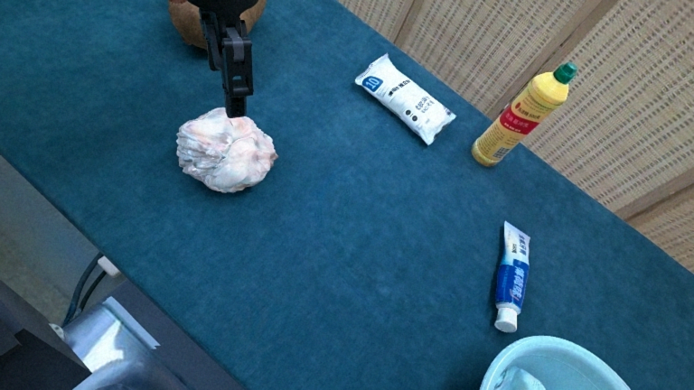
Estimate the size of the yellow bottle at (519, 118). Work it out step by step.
True span ~ 20.1 cm
Edge pixels: (477, 161), (557, 81)
Span in the image = sqrt((557 - 477)**2 + (161 - 81)**2) = 113 px
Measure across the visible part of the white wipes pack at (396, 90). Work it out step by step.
True span ~ 19.5 cm
Edge pixels: (369, 65), (441, 132)
Span in the image = sqrt((441 - 369)**2 + (132 - 65)**2) = 98 px
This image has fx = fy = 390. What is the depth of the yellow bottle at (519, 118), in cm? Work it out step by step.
Depth = focal length * true span / span in the image = 390 * 20.1 / 113 = 69.4 cm
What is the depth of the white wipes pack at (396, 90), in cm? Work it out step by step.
Depth = focal length * true span / span in the image = 390 * 19.5 / 98 = 77.6 cm
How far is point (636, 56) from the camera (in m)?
0.995
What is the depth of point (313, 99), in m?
0.708
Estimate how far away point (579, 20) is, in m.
1.069
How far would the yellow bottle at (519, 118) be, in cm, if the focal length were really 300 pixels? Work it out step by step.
Depth = focal length * true span / span in the image = 300 * 20.1 / 113 = 53.4 cm
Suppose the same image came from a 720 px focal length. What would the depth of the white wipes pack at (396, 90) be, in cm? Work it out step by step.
Depth = focal length * true span / span in the image = 720 * 19.5 / 98 = 143.3 cm
